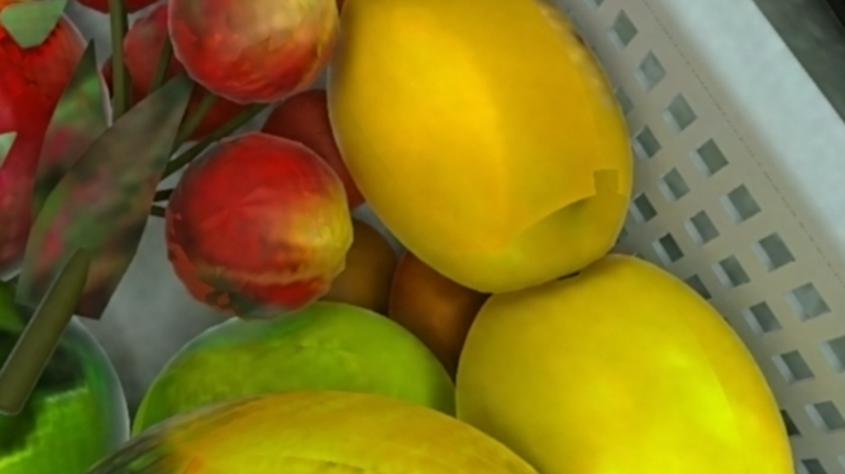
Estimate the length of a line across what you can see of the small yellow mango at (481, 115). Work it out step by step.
True size ≈ 5.8 cm
Edges: (367, 202), (584, 39)
Size in the image = √((584 - 367)² + (202 - 39)²) = 271 px
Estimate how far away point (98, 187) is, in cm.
17.4
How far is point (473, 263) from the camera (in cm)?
17.2
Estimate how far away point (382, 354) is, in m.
0.18
